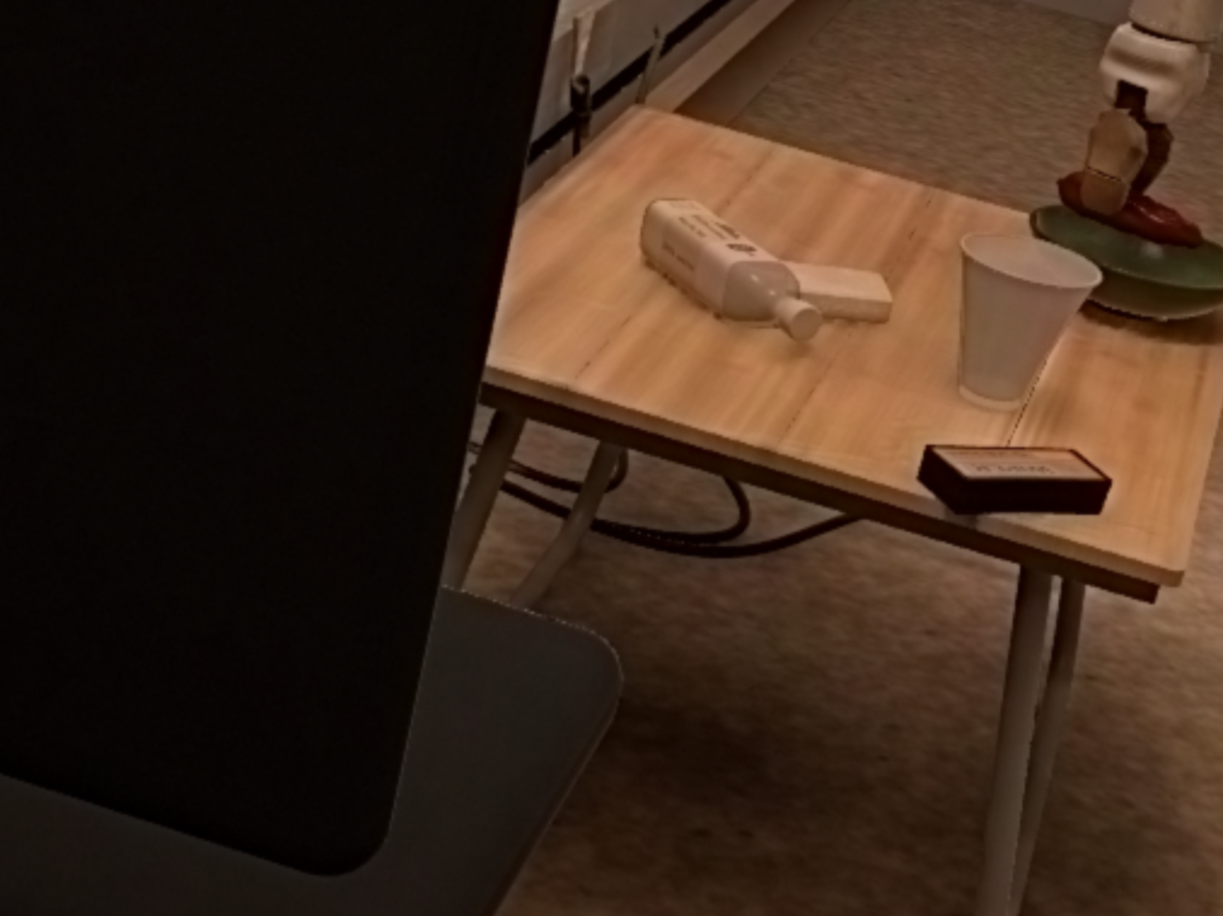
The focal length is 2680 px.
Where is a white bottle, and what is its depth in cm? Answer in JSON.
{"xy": [706, 254], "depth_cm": 214.7}
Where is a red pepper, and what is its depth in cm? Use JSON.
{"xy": [1156, 221], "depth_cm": 233.8}
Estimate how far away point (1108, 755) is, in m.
2.613
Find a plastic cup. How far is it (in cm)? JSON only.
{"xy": [997, 346], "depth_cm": 205.6}
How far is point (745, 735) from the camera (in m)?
2.485
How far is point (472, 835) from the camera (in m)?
1.277
